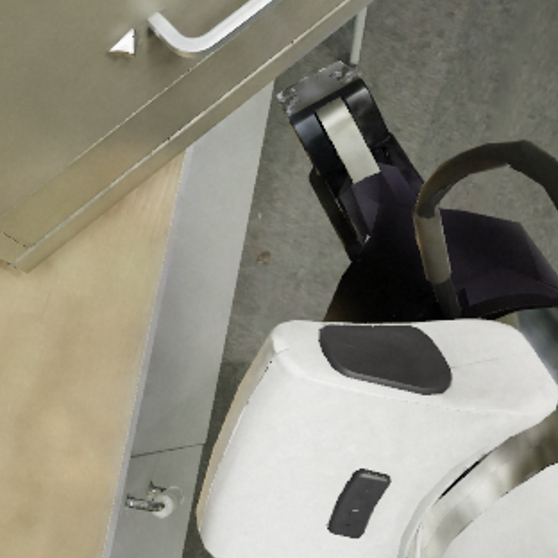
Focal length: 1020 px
- What's the camera's distance to the spot at (245, 533)?
- 254 mm
- The spot at (428, 426) or the spot at (129, 124): which one is nearer the camera?
- the spot at (428, 426)
- I'd like to know how much farther the spot at (181, 374) is than the spot at (557, 295) from where the camera is.
- 780 mm
- Camera distance of the spot at (167, 483)?
- 1120 mm
